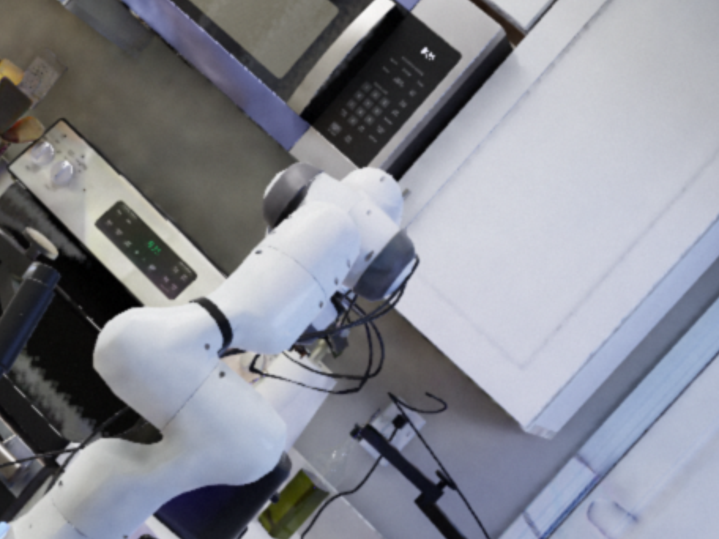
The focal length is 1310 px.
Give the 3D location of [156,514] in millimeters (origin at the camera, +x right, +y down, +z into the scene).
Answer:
(-315, 381, 2021)

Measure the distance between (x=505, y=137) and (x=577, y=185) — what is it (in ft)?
0.50

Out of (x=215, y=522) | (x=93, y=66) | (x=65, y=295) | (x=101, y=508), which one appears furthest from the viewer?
(x=93, y=66)

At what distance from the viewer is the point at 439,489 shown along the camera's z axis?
6.491ft

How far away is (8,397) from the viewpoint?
2064 millimetres

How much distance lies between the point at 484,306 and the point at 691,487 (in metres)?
0.52

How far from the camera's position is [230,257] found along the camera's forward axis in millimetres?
2725

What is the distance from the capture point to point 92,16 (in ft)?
8.70

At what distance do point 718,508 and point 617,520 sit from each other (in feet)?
0.60

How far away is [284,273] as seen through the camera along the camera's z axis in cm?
155.1

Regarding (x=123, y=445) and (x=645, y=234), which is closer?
(x=123, y=445)

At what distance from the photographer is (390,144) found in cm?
223.9

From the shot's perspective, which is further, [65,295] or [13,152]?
[13,152]

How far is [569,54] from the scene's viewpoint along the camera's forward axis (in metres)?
2.26

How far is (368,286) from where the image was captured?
168.7cm

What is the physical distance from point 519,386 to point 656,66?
584mm

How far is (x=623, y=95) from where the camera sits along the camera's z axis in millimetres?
2220

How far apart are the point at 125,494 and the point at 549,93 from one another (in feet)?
3.67

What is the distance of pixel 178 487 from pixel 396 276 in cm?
39.5

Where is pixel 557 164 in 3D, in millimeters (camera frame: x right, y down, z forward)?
(336, -178, 2231)

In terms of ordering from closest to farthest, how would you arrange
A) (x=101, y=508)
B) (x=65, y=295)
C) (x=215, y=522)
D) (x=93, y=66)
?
1. (x=101, y=508)
2. (x=215, y=522)
3. (x=65, y=295)
4. (x=93, y=66)

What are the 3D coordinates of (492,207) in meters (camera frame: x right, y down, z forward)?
(0.228, -0.107, 2.250)

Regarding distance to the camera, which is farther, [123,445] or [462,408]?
[462,408]
